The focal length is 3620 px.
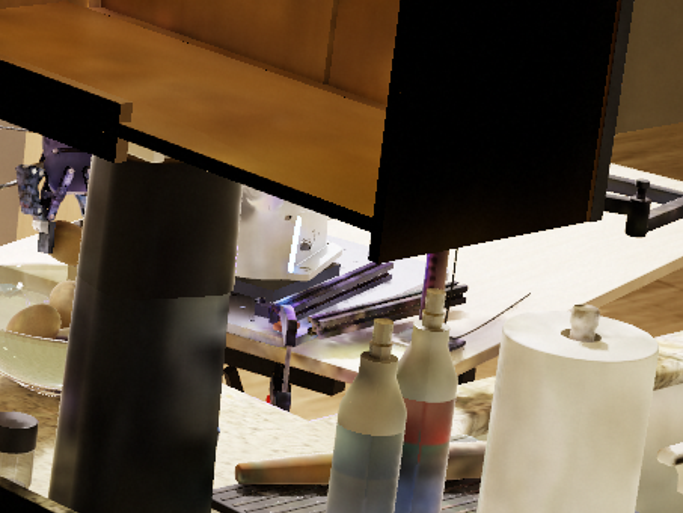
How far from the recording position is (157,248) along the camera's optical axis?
366.1 cm

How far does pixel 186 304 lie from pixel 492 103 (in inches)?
21.47

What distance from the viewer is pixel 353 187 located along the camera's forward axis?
3309 millimetres

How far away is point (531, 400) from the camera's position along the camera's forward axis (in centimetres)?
362.0

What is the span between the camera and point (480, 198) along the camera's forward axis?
10.846ft

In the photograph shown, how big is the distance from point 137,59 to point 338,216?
1.642 feet

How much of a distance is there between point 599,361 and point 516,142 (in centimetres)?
35.6

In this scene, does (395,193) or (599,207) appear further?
(599,207)

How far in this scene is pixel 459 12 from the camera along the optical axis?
320.8cm

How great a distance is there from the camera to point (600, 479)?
363.5 cm

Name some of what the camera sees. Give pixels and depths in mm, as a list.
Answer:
- rolling pin [300,469]: 3961 mm

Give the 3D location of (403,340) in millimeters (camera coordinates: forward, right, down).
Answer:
(4761, 81, 110)

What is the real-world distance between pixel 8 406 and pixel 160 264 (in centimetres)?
54.6

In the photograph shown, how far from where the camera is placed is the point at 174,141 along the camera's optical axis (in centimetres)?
339.1

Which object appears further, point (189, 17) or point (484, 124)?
point (189, 17)

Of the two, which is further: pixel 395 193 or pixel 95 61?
pixel 95 61

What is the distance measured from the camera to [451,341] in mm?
4780

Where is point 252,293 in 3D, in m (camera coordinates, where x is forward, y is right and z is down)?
(4.836, -0.119, 0.049)
